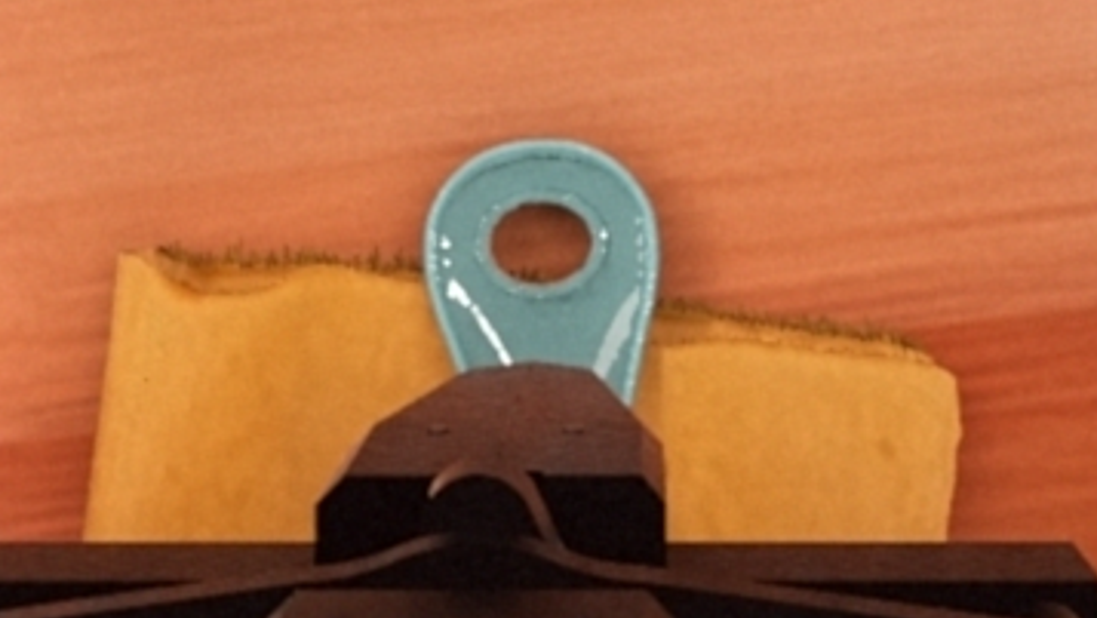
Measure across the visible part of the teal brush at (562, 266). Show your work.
Actual size ≈ 3.0 cm
Edge pixels: (424, 238), (656, 286)
Size in pixels = √((656 - 424)² + (286 - 238)²) = 237 px
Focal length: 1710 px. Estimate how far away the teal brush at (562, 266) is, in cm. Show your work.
Depth = focal length · actual size / size in pixels = 1710 · 3.0 / 237 = 21.6 cm
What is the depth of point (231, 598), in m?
0.123
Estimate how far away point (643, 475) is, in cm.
13.8
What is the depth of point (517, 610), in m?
0.117
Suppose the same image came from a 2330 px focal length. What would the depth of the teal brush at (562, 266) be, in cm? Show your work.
Depth = focal length · actual size / size in pixels = 2330 · 3.0 / 237 = 29.5 cm
